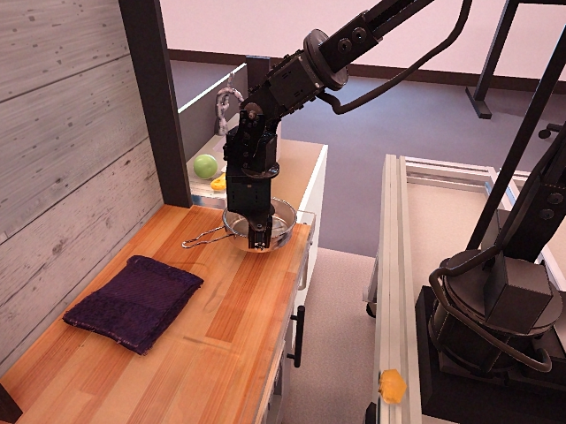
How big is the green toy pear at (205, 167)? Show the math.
Actual span ≈ 4.0 cm
Edges: (205, 154), (205, 179)
Span in pixels = 179 − 154 = 25 px
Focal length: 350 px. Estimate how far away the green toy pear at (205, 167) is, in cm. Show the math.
Depth = focal length × actual span ÷ span in pixels = 350 × 4.0 ÷ 25 = 56.0 cm
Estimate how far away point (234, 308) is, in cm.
40.5
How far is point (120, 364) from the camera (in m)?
0.349
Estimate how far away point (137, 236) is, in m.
0.504
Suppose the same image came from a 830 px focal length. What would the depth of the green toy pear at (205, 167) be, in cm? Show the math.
Depth = focal length × actual span ÷ span in pixels = 830 × 4.0 ÷ 25 = 132.8 cm
